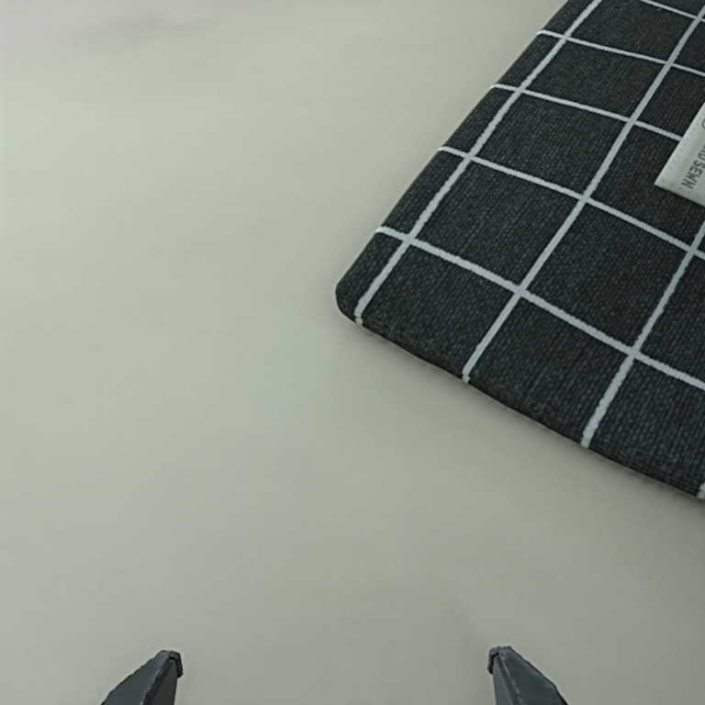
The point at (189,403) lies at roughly 21.7 centimeters from the camera.
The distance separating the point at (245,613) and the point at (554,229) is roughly 13.7 centimeters.
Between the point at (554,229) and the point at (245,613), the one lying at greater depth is the point at (554,229).
